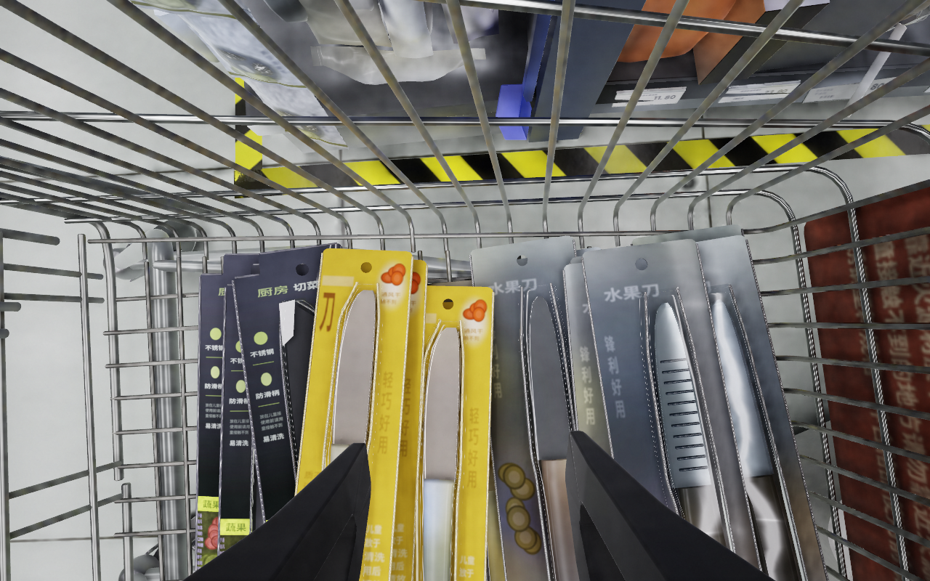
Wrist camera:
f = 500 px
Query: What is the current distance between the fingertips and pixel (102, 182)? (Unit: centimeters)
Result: 34.7
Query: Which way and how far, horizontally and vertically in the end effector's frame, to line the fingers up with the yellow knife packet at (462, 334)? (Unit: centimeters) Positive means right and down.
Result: [-0.5, +9.6]
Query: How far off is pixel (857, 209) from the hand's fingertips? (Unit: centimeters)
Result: 29.8
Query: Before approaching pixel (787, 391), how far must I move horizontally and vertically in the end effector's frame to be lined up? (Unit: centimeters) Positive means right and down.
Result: [+21.5, +12.5]
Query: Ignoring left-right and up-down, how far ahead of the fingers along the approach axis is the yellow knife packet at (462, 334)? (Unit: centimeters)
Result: 21.8
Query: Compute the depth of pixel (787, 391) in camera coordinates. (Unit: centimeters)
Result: 34.0
